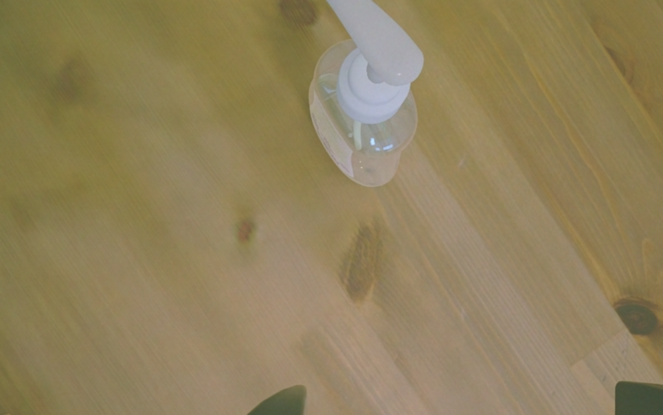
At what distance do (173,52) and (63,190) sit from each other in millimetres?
114

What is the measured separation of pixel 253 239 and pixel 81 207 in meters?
0.113

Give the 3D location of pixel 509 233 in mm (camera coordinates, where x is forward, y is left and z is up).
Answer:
(341, -118, -17)

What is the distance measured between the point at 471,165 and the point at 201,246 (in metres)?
0.186

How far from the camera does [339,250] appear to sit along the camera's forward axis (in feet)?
1.107

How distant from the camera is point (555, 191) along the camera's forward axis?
13.44 inches

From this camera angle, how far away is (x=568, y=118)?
342 millimetres

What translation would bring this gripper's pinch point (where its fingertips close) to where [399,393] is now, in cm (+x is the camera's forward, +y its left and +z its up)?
(20.1, -0.9, -6.8)

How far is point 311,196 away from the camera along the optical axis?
0.337m

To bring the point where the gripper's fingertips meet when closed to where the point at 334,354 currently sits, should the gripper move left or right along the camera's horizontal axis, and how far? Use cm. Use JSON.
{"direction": "left", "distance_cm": 3.4}

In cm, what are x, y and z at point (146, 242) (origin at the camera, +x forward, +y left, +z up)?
(33.4, 12.1, -2.3)

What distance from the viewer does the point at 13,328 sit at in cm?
33.2

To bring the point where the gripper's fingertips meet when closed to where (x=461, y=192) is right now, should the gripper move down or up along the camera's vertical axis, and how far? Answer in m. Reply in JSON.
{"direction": "up", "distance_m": 0.063}

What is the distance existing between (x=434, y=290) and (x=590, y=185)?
0.413 feet

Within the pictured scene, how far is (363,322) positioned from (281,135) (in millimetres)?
134

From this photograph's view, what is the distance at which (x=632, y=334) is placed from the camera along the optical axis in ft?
1.123

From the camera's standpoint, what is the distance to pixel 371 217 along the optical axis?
13.31 inches

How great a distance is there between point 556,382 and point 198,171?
0.274 m

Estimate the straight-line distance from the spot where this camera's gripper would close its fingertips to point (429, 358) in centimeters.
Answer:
20.8

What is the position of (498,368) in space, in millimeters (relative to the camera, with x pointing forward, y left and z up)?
(340, -110, -106)

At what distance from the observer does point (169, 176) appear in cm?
33.5

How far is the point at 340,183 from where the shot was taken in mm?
338
